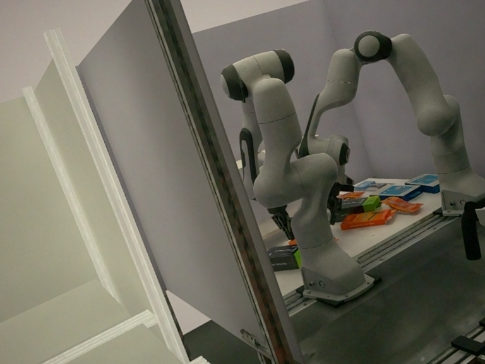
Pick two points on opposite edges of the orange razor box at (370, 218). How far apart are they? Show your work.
True size ≈ 19.9 cm
Edges: (340, 224), (392, 215)
Size in the image = √((392 - 340)² + (224 - 215)²) = 53 px
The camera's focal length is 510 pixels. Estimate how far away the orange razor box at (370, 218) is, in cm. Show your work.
Depth = focal length × true size / size in the image = 510 × 19.9 / 53 = 191.5 cm
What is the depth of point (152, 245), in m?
2.076
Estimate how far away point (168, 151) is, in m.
1.437
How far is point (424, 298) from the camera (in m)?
1.283
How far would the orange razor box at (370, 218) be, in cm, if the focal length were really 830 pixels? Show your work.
Depth = focal length × true size / size in the image = 830 × 19.9 / 53 = 311.6 cm
